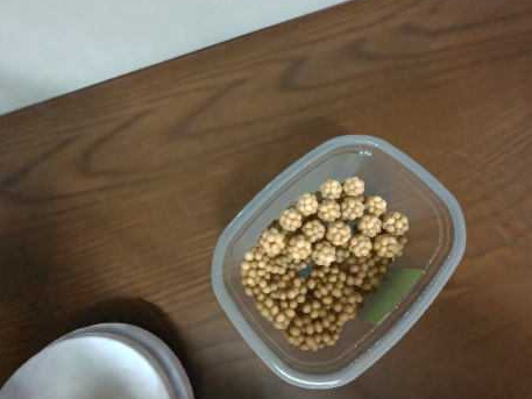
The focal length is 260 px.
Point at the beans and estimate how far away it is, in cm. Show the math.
Pixel: (312, 334)
Opposite edges: (301, 347), (324, 308)
Size in the image = √((324 − 301)² + (347 − 308)²) = 45 px
Actual size ≈ 3.0 cm
Distance from the camera = focal length × actual size ÷ size in the image = 260 × 3.0 ÷ 45 = 17.3 cm
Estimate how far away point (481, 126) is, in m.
0.265
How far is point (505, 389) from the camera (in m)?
0.196
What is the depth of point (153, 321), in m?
0.226
